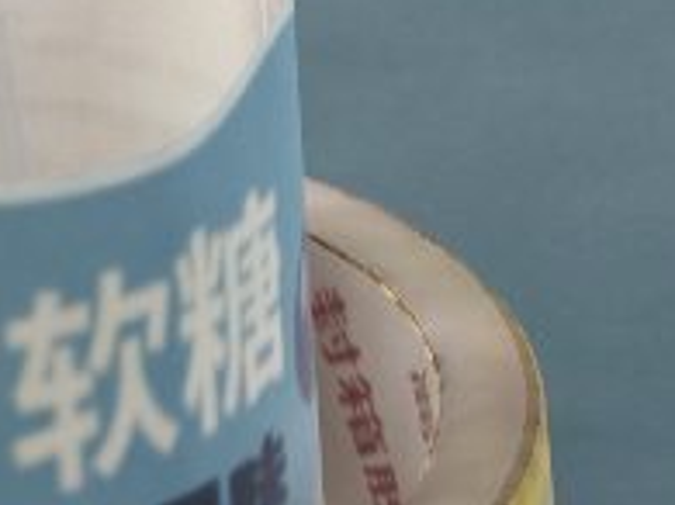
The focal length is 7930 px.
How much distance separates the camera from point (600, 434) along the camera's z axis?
25.33 inches

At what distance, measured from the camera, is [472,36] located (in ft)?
2.337

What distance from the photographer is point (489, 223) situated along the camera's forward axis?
679 mm

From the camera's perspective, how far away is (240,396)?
0.521m

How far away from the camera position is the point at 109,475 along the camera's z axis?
0.514 meters

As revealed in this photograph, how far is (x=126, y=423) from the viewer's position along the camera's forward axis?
0.514 m

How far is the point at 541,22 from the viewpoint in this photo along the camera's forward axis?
71.4 cm

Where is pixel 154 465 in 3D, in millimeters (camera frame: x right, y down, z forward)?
(-12, 14, 516)

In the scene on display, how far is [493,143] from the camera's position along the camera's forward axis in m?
0.693

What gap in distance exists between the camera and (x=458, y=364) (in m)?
0.543
